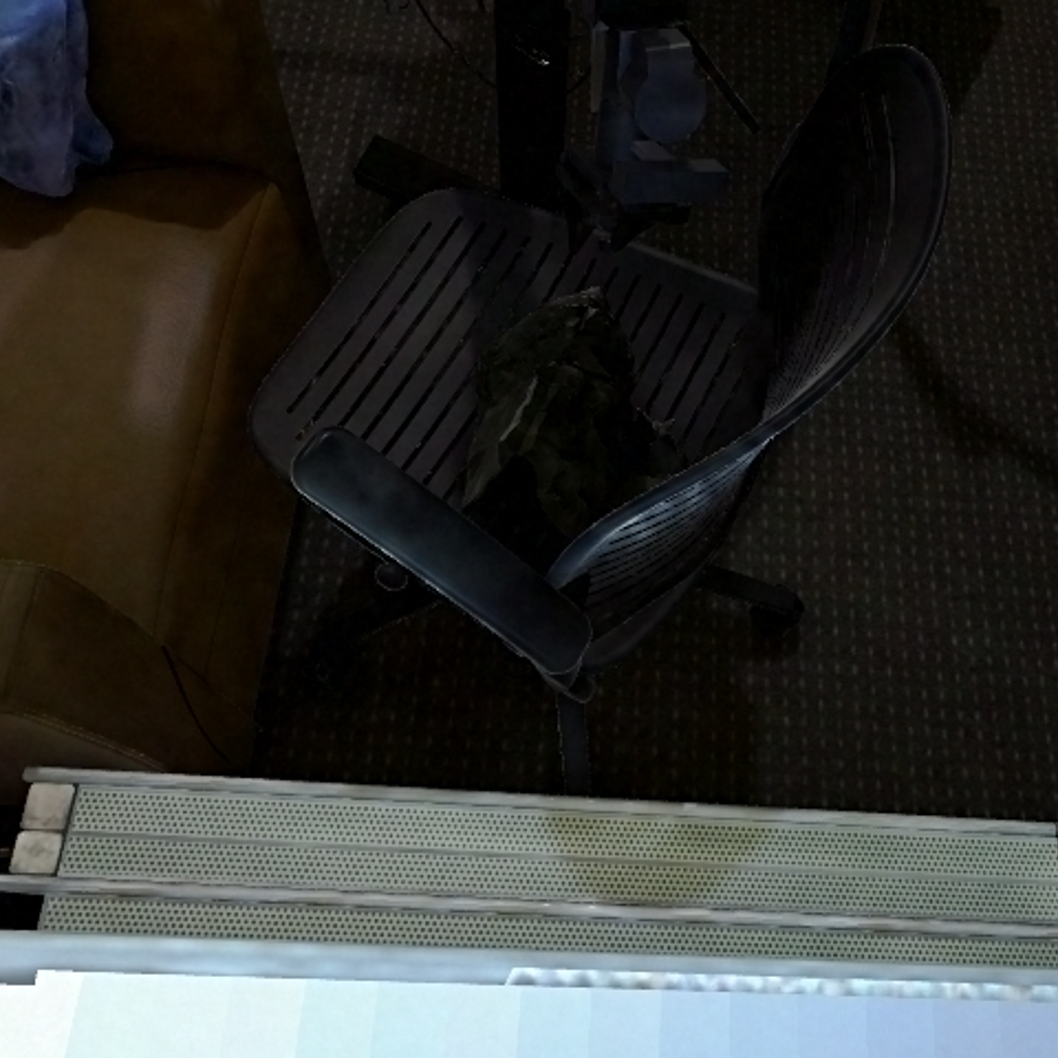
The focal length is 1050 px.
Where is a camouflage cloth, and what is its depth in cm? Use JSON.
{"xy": [618, 450], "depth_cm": 106.2}
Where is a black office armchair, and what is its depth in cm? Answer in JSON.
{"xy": [825, 305], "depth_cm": 82.5}
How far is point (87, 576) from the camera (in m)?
0.963
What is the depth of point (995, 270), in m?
1.783
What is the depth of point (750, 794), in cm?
140.3
